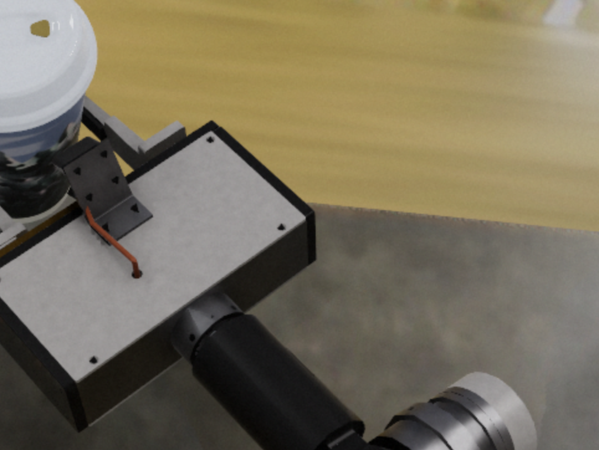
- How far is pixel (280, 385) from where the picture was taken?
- 66.1 cm, roughly.
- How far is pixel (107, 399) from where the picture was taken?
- 69.4 cm, roughly.
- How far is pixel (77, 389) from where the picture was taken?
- 67.0 cm, roughly.
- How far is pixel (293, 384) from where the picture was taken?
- 66.1 cm, roughly.
